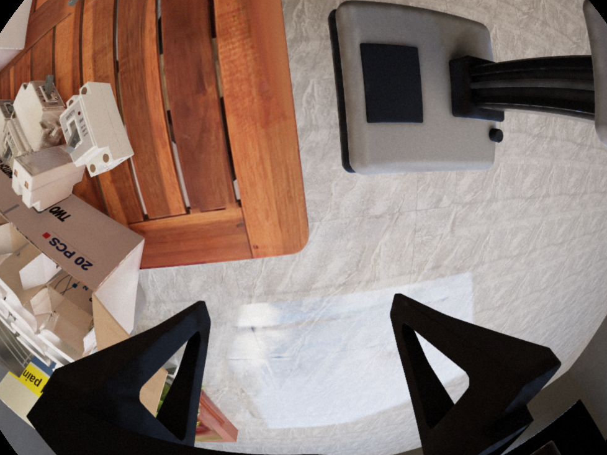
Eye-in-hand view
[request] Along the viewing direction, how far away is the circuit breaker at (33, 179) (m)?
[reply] Around 0.118 metres.
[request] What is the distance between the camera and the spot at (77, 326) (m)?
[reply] Maybe 0.165 metres.
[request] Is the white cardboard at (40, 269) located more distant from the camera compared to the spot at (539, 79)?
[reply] no
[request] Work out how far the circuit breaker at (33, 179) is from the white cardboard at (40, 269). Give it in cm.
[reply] That's roughly 7.8 centimetres.
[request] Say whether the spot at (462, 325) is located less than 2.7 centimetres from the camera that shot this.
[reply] no
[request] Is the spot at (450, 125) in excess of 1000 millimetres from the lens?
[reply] no
